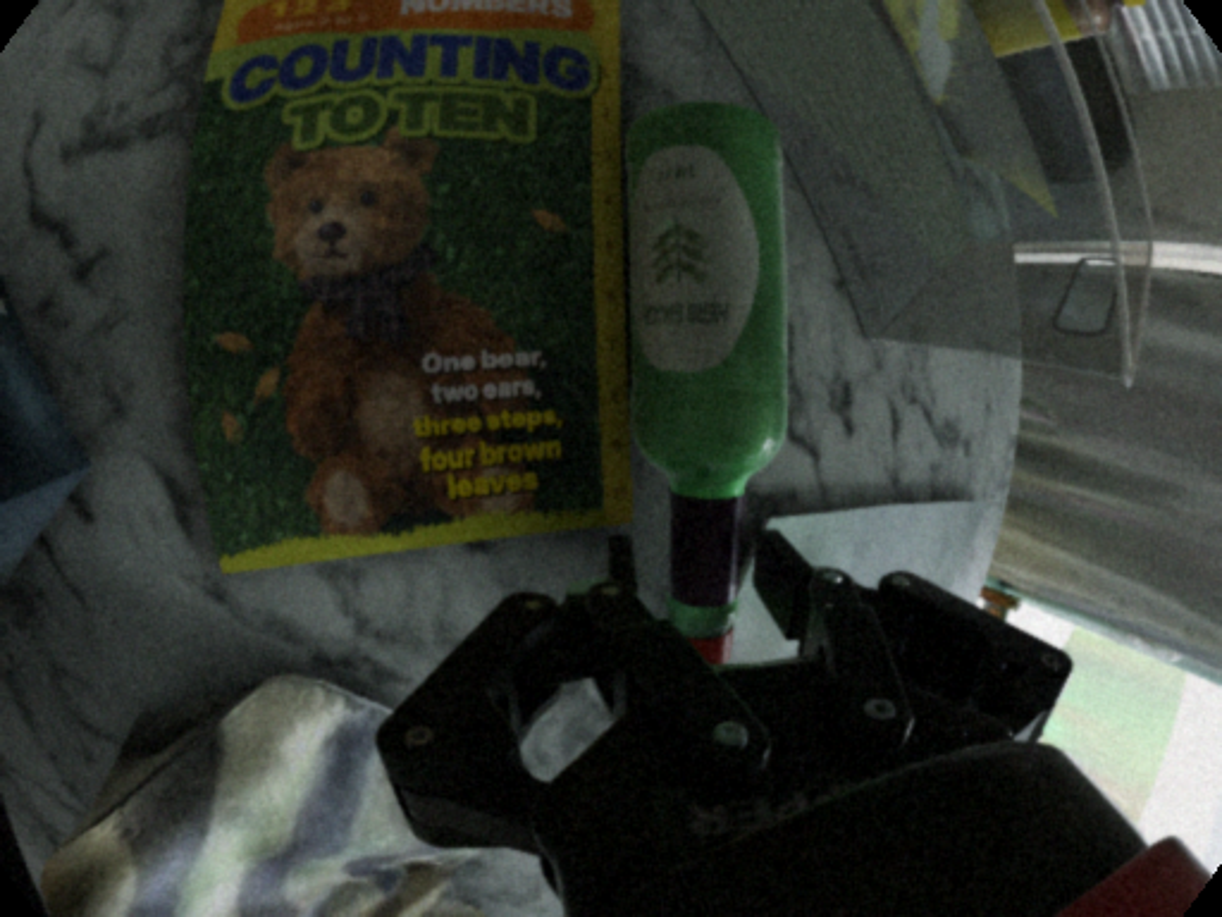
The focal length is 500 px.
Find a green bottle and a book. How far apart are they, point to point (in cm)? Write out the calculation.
Green bottle: pixel (721, 395), depth ≈ 12.8 cm
Book: pixel (387, 302), depth ≈ 12.5 cm
Offset in the image plane ≈ 9.4 cm
Depth offset = 12.8 - 12.5 = 0.3 cm
Straight-line distance = sqrt(offset in the image plane^2 + depth offset^2) = sqrt(9.4^2 + 0.3^2) = 9.4 cm
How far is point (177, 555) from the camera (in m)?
0.11
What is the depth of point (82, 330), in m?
0.09
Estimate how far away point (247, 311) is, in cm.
10.8
